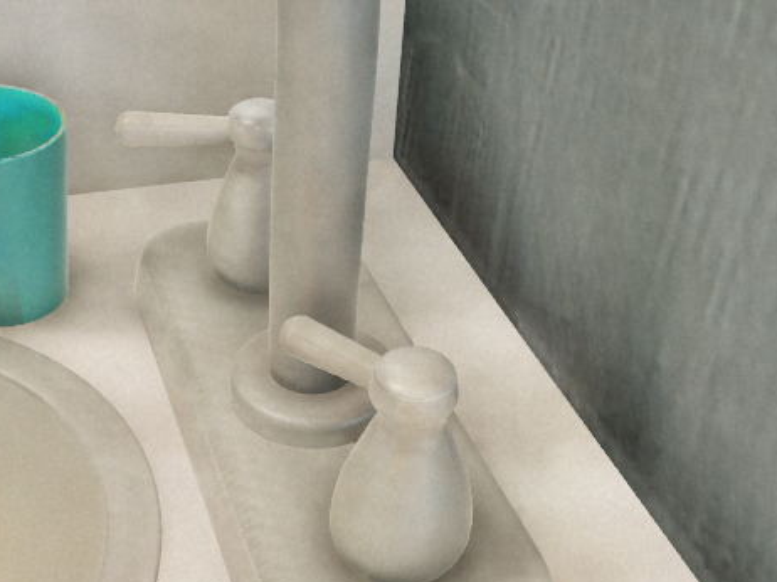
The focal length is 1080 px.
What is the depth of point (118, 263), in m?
0.306
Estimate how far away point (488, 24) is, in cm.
29.3
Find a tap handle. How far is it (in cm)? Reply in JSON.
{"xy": [396, 500], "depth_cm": 20.1}
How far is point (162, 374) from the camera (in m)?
0.271
